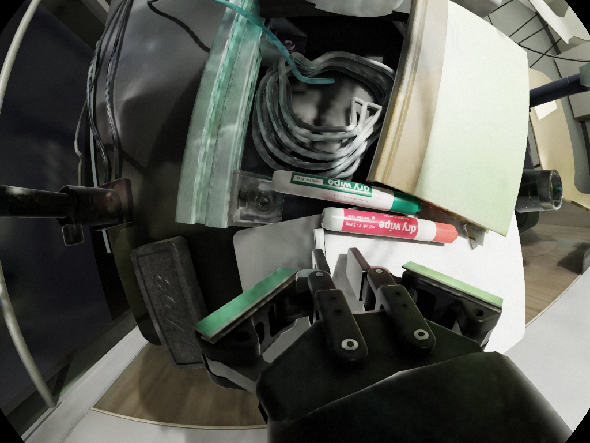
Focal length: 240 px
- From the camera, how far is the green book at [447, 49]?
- 14.2 cm.
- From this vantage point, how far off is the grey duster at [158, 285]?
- 18.2 cm.
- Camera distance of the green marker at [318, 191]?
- 17.4 cm.
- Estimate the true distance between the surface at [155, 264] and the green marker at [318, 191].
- 14.9 cm.
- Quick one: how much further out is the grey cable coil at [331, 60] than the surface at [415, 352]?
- 13.1 cm.
